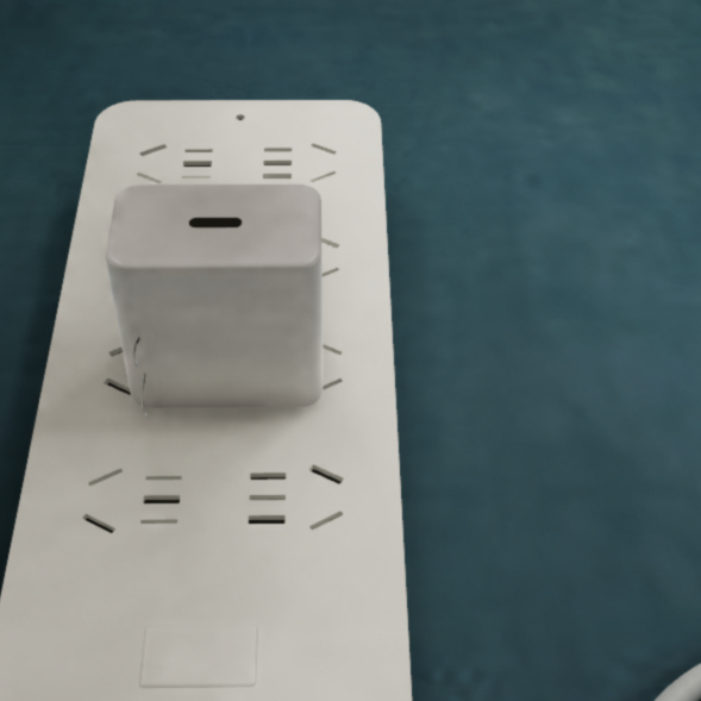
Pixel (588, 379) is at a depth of 36.9 centimetres.
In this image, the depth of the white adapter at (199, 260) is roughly 28.6 centimetres.
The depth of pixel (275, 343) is 30.4 centimetres.
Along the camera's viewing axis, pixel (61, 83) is 46.5 centimetres out.
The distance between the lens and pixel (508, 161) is 43.7 centimetres.
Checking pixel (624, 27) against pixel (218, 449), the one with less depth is pixel (218, 449).
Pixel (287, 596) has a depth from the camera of 28.5 centimetres.
